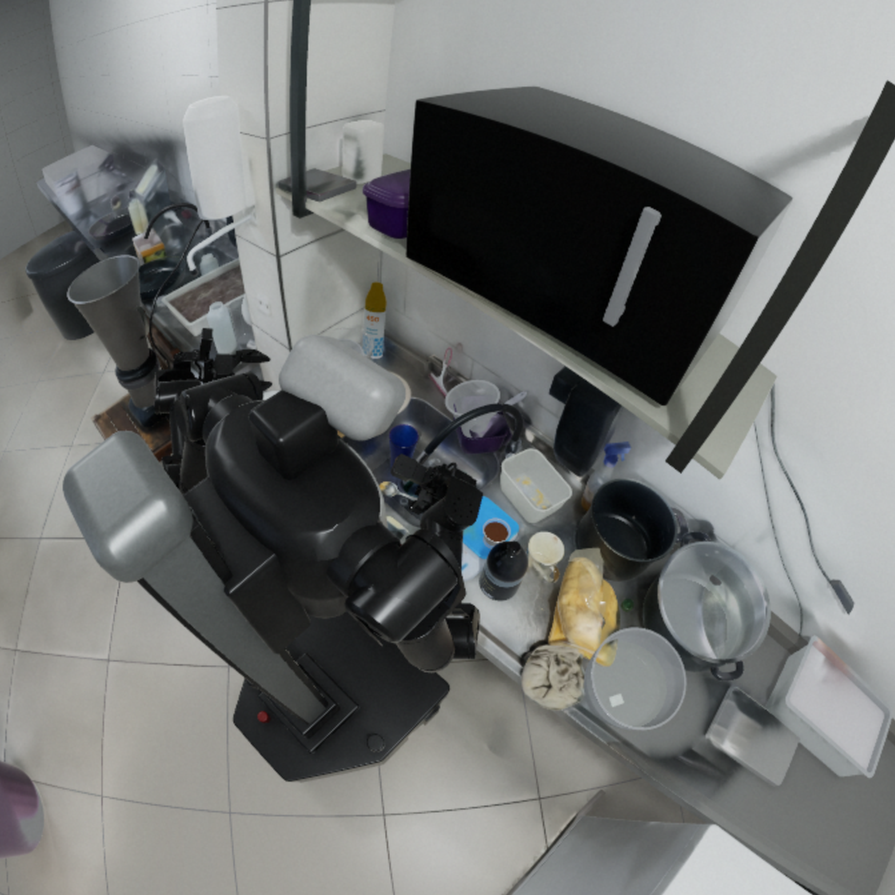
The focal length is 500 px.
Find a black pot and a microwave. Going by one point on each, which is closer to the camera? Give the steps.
Black pot: pixel (615, 520), depth ≈ 133.8 cm
Microwave: pixel (619, 214), depth ≈ 52.6 cm
Depths: 52.6 < 133.8
Closer to the camera: microwave
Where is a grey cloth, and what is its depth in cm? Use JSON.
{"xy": [552, 675], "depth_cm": 104.7}
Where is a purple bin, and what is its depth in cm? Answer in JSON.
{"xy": [12, 790], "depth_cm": 99.8}
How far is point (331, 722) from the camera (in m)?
1.370
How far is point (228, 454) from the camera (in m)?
0.616
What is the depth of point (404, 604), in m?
0.582
